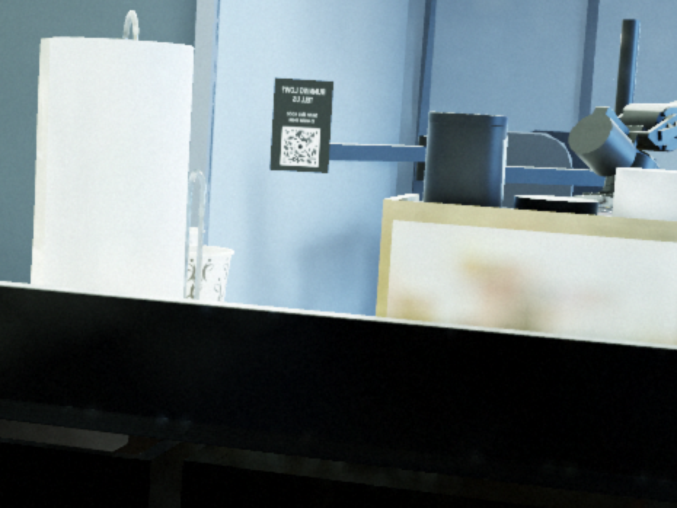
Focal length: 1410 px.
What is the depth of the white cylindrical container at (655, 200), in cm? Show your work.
Physical size ≈ 3.9 cm
Edge pixels: (654, 219), (658, 170)
Apparent size = sqrt((658 - 654)^2 + (219 - 170)^2) = 49 px
Distance = focal length * physical size / apparent size = 1410 * 3.9 / 49 = 112.2 cm
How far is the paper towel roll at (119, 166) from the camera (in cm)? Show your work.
Physical size ≈ 14.6 cm
Edge pixels: (36, 163), (187, 170)
Apparent size = sqrt((187 - 36)^2 + (170 - 163)^2) = 151 px
Distance = focal length * physical size / apparent size = 1410 * 14.6 / 151 = 136.3 cm
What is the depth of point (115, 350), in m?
1.236
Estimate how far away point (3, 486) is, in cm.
128.5
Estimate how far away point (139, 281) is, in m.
1.296
